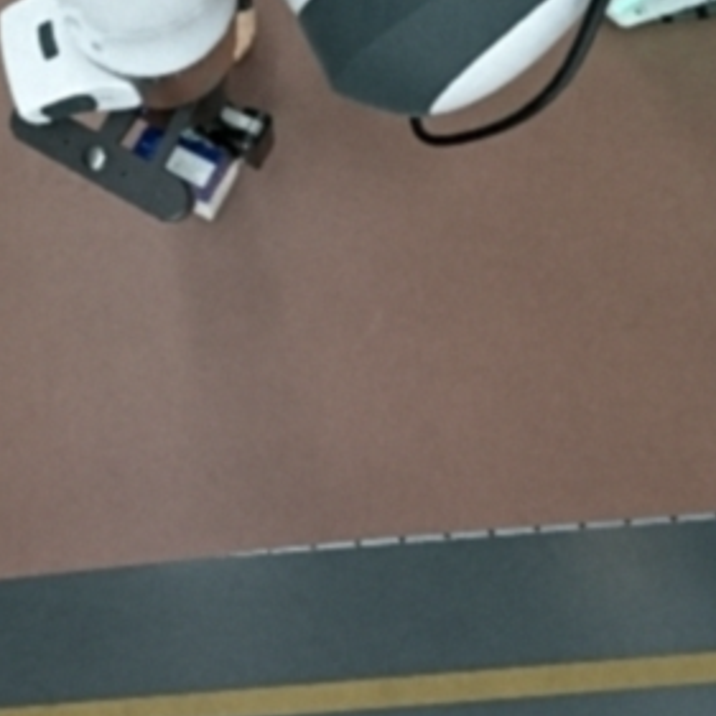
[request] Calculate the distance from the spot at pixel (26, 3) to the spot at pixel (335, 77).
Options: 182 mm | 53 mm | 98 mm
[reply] 182 mm
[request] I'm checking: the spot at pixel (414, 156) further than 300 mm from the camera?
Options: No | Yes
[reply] Yes
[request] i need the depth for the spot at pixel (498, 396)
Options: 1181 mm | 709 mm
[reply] 709 mm
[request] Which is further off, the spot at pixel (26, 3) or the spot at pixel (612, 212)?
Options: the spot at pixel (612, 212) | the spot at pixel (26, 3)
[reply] the spot at pixel (612, 212)
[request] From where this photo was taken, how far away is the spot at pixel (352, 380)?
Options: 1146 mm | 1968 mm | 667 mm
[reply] 667 mm
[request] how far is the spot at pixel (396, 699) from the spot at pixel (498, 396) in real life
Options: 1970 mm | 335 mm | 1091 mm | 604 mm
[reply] 1091 mm
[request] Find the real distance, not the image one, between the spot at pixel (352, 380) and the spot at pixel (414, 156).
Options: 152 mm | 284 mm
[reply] 284 mm
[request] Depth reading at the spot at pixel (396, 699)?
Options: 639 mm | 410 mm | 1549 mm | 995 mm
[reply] 1549 mm
